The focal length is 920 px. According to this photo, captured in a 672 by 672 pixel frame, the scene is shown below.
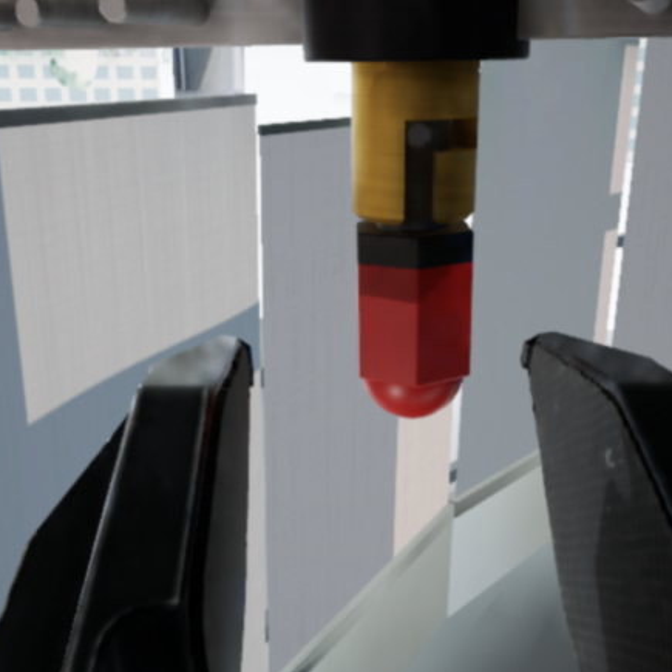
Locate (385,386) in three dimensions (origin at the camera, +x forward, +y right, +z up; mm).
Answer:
(115, 6, -6)

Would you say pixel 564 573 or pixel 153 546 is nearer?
pixel 153 546

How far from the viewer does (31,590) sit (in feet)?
0.220

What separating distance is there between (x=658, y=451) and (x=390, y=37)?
0.167ft

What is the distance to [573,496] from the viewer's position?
0.292 feet

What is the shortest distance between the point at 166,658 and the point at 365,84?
2.72 inches

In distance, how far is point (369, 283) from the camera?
0.112 meters

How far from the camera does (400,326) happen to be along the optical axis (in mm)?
111

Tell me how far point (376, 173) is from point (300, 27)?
19 millimetres

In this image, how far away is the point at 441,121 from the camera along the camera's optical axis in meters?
0.108

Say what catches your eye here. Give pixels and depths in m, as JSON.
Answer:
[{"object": "aerial", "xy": [456, 13], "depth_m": 0.096}]

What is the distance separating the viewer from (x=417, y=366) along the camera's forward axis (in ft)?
0.367

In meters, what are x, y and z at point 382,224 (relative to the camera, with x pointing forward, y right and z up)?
(0.113, 0.006, 0.013)

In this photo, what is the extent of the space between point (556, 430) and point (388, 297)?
27 mm

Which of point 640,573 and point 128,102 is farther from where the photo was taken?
point 128,102

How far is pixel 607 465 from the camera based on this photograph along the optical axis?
0.260ft

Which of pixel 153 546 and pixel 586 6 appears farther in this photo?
pixel 586 6

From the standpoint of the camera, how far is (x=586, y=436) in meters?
0.085
